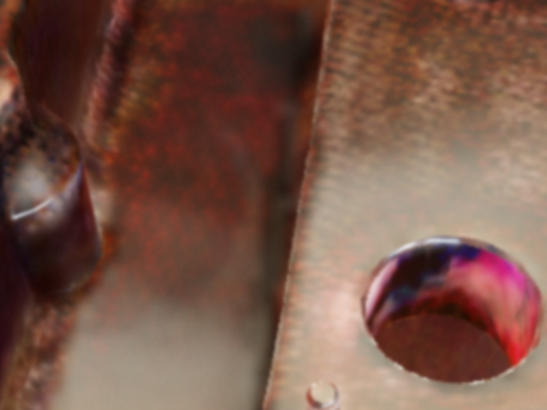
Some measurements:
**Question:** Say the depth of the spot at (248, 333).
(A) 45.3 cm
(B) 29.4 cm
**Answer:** (B)

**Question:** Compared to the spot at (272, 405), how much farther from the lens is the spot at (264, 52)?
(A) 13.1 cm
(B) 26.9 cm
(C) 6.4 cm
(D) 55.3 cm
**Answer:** (A)

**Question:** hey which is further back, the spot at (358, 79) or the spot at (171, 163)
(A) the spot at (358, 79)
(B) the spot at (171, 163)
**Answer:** (B)

